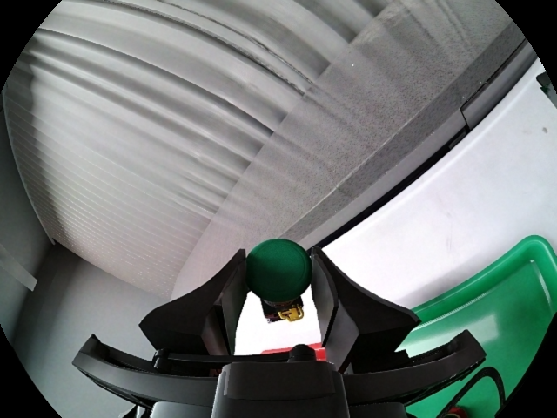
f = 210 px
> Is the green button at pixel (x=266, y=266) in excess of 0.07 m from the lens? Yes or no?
Yes
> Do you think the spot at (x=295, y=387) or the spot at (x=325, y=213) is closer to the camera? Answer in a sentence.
Of the two, the spot at (x=295, y=387) and the spot at (x=325, y=213), the one nearest the camera is the spot at (x=295, y=387).
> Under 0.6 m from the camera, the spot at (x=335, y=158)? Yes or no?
Yes
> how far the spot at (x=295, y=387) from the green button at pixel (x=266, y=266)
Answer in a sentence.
The segment joining the spot at (x=295, y=387) and the green button at pixel (x=266, y=266) has a length of 0.083 m.
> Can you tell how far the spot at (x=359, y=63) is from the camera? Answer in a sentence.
The picture puts the spot at (x=359, y=63) at a depth of 0.407 m.
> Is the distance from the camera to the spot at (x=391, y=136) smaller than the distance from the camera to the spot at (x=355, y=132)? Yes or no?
Yes
